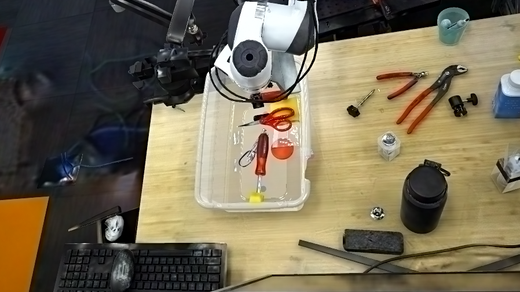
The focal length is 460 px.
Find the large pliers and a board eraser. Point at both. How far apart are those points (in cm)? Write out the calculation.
Large pliers: at (450, 70), depth ≈ 119.5 cm
Board eraser: at (388, 240), depth ≈ 101.4 cm
Offset across the image ≈ 44.5 cm
Depth offset = 119.5 - 101.4 = 18.1 cm
Straight-line distance = √(offset across the image² + depth offset²) = √(44.5² + 18.1²) = 48.0 cm
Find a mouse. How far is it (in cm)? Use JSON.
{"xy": [123, 284], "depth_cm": 106.9}
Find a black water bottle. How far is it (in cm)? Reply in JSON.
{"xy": [428, 215], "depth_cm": 90.8}
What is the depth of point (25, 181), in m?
2.42
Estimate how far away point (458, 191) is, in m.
1.05
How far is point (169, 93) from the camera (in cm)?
140.0
